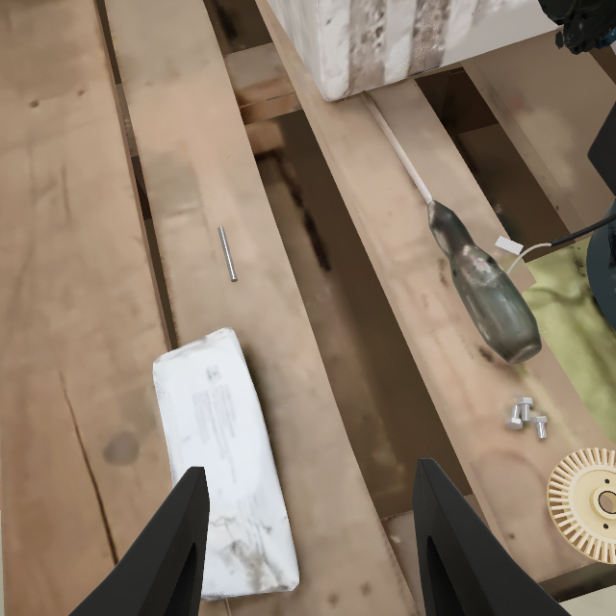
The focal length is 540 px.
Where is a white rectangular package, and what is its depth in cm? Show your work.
Position in the image: (215, 384)
Endpoints: (191, 341), (252, 593)
Size in pixels = sqrt((252 - 191)^2 + (593 - 341)^2) = 259 px
True size ≈ 14.7 cm
Depth = focal length * true size / size in pixels = 540 * 14.7 / 259 = 30.6 cm
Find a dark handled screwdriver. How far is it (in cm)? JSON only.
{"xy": [495, 325], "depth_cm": 32.1}
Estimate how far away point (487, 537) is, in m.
0.09
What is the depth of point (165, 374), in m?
0.33
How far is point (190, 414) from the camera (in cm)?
31.0
